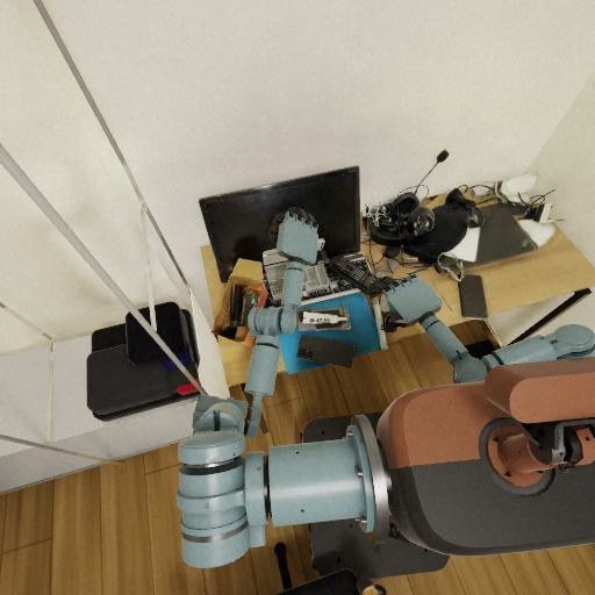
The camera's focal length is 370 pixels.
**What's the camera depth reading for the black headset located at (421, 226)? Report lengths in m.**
I'd say 1.20 m.

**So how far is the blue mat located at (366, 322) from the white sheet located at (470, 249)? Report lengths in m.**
Estimated: 0.44 m.

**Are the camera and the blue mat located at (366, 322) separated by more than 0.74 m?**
yes

